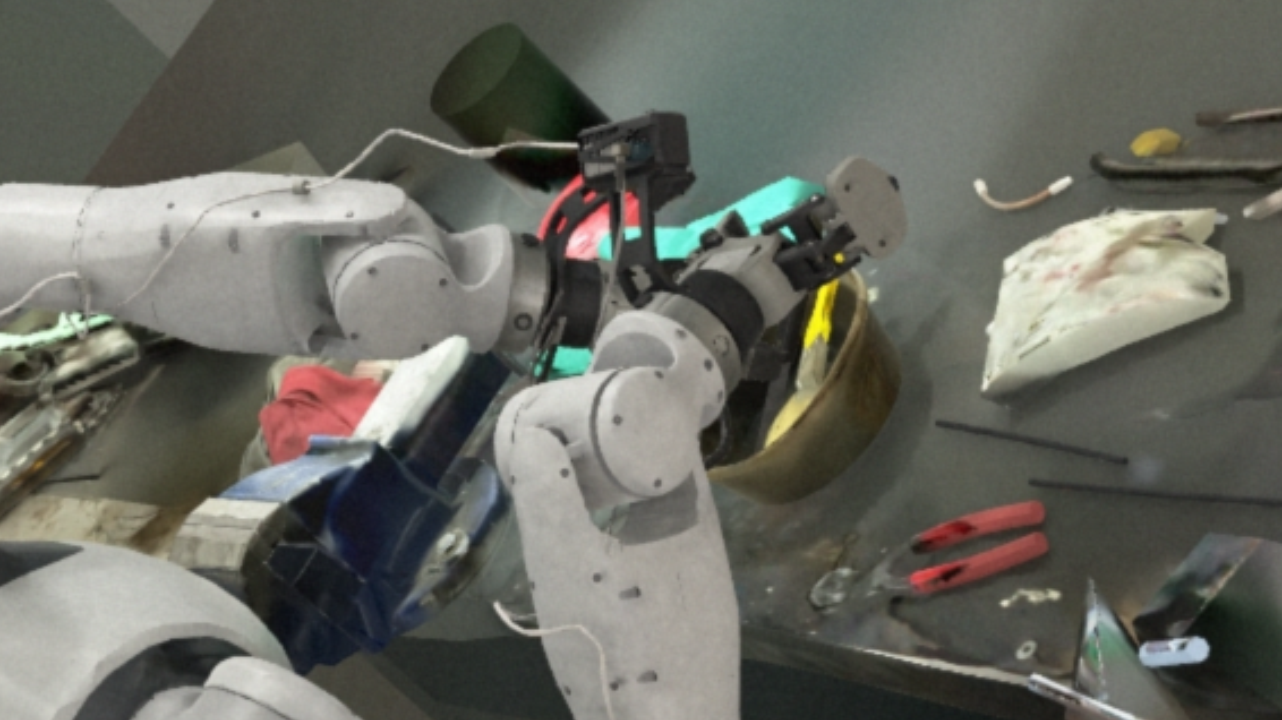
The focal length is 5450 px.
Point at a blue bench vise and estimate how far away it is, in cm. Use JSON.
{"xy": [449, 521], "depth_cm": 382.1}
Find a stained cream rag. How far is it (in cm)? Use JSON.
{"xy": [1147, 288], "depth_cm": 339.9}
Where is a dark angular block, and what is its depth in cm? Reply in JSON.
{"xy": [1251, 614], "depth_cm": 309.6}
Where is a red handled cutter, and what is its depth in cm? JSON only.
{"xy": [830, 587], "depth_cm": 346.0}
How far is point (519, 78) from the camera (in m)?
4.026
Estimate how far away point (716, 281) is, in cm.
313.0
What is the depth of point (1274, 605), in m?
3.097
